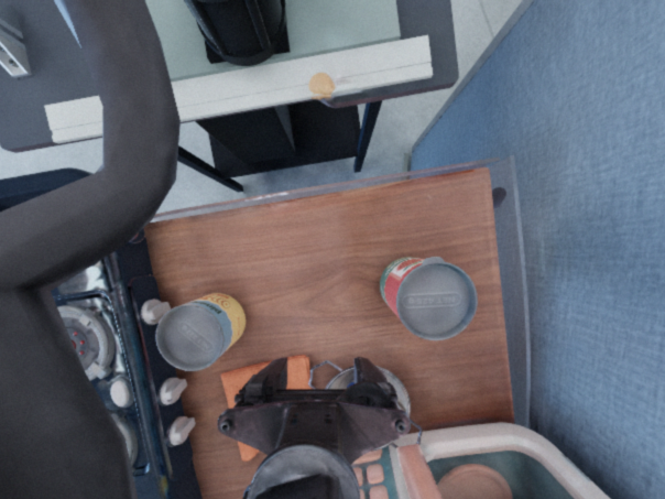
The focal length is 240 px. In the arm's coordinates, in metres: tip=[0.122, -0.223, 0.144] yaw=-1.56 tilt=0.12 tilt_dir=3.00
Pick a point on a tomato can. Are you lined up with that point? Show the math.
Tomato can: pixel (436, 303)
Where the gripper would land: (326, 331)
Offset right in the picture ≈ 0.097 m
Offset up in the picture ≈ 0.052 m
Picture right, in the arm's axes = (cos(yaw), sin(yaw)) = (cos(-1.56), sin(-1.56)) = (0.011, -1.000)
Picture up, in the arm's axes = (-sin(yaw), cos(yaw)) = (1.000, 0.011)
Move = offset right × picture right + offset up × picture up = 0.097 × (0.011, -1.000) + 0.052 × (1.000, 0.011) = (0.053, -0.096) m
Target = tip + move = (0.122, -0.223) + (0.053, -0.096) = (0.175, -0.319) m
Length of the move = √(0.053² + (-0.096)²) = 0.110 m
Lined up (within 0.02 m)? 0.110 ≥ 0.02, so no
